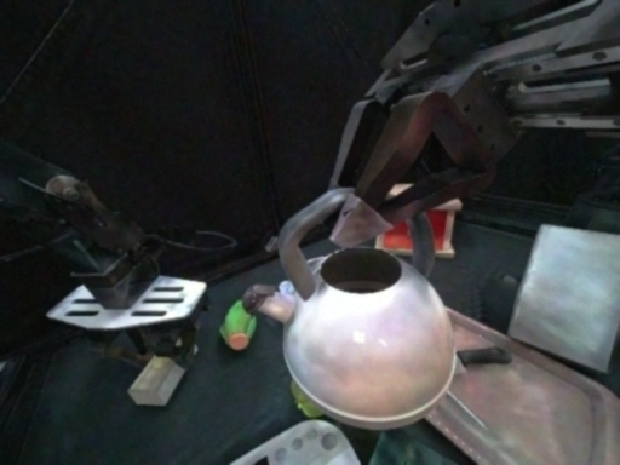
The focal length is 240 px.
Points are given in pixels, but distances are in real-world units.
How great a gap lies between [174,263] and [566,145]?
0.915 metres

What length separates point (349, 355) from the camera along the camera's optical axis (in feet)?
0.413

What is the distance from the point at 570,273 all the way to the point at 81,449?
53.3 centimetres

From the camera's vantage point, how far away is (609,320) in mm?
229

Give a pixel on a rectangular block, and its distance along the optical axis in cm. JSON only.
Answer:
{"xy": [162, 380], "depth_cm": 25.8}

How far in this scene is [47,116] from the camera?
11.70 inches

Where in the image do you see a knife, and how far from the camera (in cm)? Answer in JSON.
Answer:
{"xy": [498, 354], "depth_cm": 26.3}

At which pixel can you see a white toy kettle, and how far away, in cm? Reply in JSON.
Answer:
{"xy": [363, 369], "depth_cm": 12.3}

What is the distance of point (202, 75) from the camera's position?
376mm

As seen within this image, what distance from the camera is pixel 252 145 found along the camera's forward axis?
0.453 meters

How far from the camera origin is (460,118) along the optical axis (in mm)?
91

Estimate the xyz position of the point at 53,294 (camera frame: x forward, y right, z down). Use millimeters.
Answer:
(350, -380, 92)

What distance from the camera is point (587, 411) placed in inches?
8.57

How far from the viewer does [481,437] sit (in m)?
0.209

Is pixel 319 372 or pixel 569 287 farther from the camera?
pixel 569 287

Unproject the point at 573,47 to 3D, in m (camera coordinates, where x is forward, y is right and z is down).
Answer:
(0.060, 0.067, -0.047)

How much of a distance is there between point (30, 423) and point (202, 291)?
25.9 cm

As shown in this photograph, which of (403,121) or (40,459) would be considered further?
(40,459)

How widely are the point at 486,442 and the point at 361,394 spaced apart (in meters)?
0.178

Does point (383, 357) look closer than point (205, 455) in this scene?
Yes
